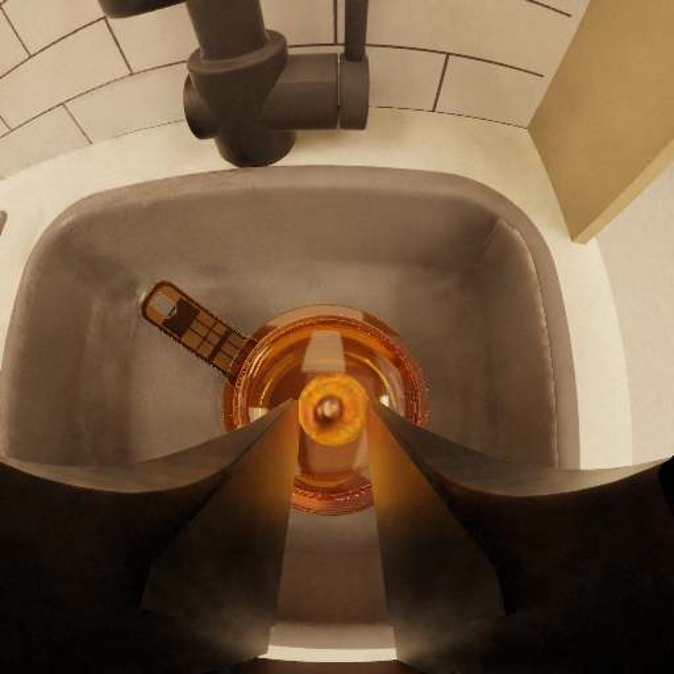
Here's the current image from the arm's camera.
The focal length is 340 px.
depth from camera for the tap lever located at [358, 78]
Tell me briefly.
About 93 millimeters.
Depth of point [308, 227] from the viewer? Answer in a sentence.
I'd estimate 147 millimeters.
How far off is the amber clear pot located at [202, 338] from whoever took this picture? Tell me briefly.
Roughly 143 millimeters.
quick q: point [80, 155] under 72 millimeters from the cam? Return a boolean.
false
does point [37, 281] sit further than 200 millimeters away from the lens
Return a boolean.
false
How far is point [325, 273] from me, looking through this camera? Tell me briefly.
Somewhere near 180 millimeters.
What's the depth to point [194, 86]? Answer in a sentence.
It's roughly 91 millimeters from the lens.
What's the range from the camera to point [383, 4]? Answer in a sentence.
It's about 87 millimeters away.
